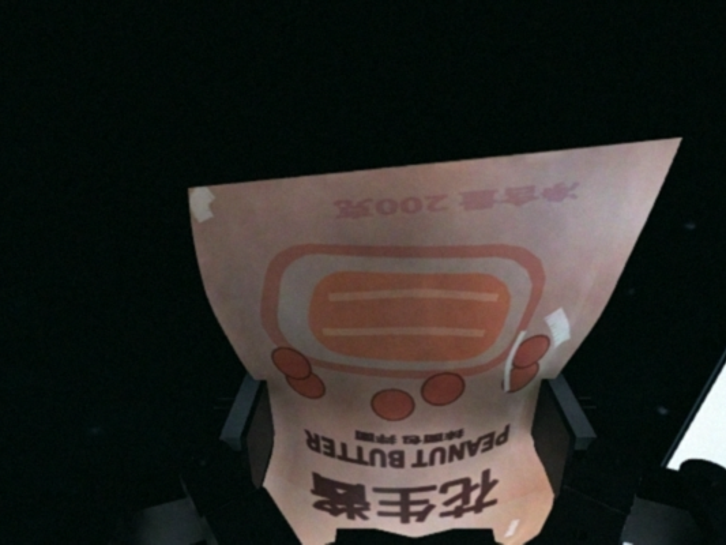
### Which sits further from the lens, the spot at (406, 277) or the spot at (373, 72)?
Between the spot at (373, 72) and the spot at (406, 277), the more distant from the lens is the spot at (373, 72).

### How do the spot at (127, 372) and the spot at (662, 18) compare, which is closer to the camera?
For the spot at (127, 372) versus the spot at (662, 18), closer to the camera is the spot at (662, 18).

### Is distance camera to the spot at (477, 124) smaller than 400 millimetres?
Yes.

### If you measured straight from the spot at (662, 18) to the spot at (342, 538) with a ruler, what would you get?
As the crow flies, the spot at (662, 18) to the spot at (342, 538) is 169 millimetres.

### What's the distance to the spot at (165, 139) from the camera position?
Judging by eye, the spot at (165, 139) is 167 millimetres from the camera.

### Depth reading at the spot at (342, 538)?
Relative to the camera, the spot at (342, 538) sits at a depth of 97 millimetres.

